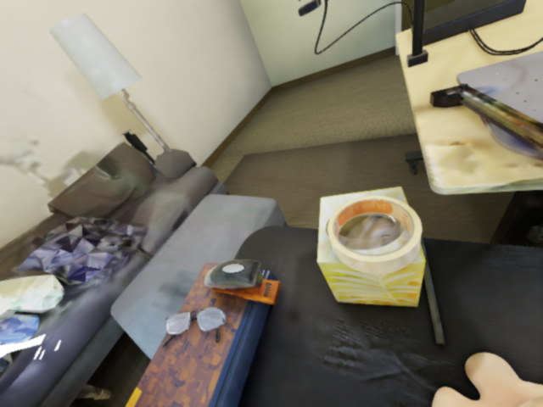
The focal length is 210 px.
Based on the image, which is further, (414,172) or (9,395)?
(414,172)

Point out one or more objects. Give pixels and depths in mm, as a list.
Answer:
- notebook [252,368]: 310 mm
- beige tape roll [378,203]: 252 mm
- glasses [183,320]: 343 mm

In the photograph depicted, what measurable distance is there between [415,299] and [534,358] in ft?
0.36

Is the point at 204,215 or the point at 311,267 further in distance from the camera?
the point at 204,215

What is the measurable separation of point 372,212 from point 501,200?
129.0 centimetres

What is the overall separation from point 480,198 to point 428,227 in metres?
0.31

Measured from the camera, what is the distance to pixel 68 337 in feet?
3.19

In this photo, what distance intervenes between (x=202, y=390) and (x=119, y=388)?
1413 mm

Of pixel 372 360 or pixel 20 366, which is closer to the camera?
pixel 372 360

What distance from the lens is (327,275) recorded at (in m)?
0.27

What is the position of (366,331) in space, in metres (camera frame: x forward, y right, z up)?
(0.290, 0.134, -0.181)

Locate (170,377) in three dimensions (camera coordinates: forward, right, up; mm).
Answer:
(303, -148, -256)

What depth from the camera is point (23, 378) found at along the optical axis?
0.87 meters

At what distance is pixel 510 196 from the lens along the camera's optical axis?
1.04m

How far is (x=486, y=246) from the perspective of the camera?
0.995 feet

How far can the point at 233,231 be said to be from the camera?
1001 millimetres

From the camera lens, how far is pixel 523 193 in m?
0.42

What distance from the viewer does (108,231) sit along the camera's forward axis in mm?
1295
